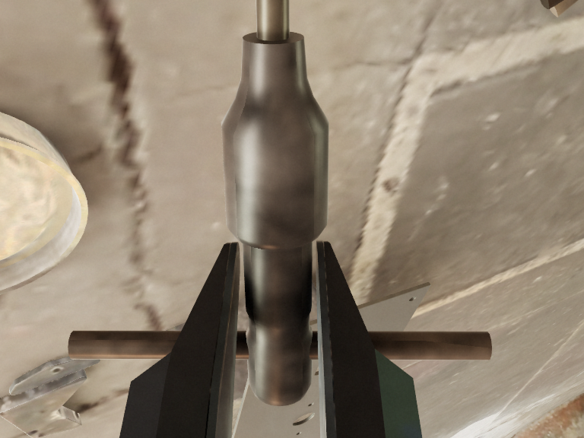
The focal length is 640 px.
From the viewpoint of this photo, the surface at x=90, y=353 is 5 inches away.
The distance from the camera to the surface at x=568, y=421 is 58 inches.
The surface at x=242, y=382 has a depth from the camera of 15 inches.
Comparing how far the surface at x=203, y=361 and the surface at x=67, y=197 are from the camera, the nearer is the surface at x=203, y=361.
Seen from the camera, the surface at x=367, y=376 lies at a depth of 3 inches.
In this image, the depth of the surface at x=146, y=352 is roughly 5 inches.
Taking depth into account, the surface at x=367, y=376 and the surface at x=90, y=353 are 2 inches apart.
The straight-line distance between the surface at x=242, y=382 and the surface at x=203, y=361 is 12 inches.
